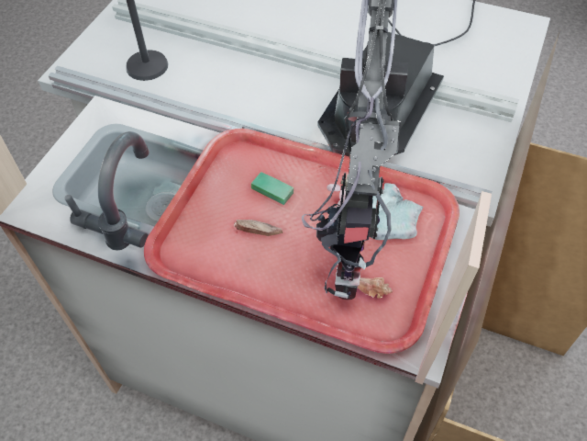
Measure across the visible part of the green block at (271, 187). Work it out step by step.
True size ≈ 6.4 cm
Edge pixels: (254, 179), (290, 197)
Size in the image = √((290 - 254)² + (197 - 179)²) = 40 px
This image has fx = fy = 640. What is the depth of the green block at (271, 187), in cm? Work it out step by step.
Distance from the camera = focal length × true size / size in the image = 640 × 6.4 / 40 = 102.4 cm
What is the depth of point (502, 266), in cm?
143.8
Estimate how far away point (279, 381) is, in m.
1.076
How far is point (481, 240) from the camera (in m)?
0.597
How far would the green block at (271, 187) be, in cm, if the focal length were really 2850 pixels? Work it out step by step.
Distance from the camera = focal length × true size / size in the image = 2850 × 6.4 / 40 = 456.0 cm
